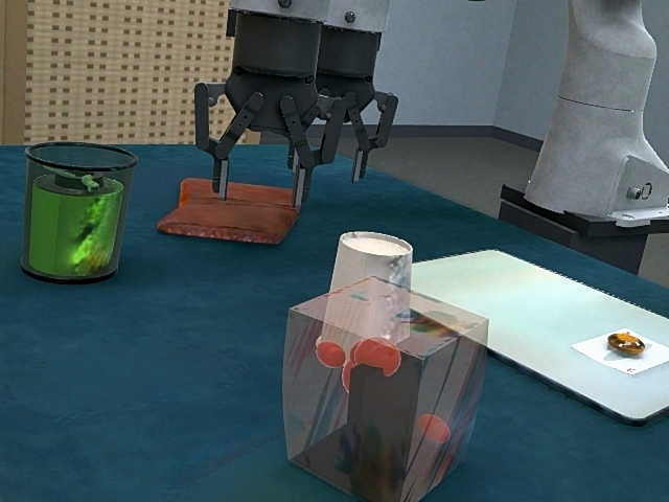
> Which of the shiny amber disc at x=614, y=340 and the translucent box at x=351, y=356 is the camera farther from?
the shiny amber disc
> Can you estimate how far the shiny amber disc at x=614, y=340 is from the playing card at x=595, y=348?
17mm
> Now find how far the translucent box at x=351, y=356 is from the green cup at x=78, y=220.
328mm
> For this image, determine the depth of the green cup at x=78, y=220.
696mm
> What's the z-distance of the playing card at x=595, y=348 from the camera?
720mm
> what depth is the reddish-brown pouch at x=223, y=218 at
900mm
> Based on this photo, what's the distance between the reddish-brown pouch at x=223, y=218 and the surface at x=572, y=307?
356mm
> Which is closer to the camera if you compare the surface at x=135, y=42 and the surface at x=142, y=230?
the surface at x=142, y=230
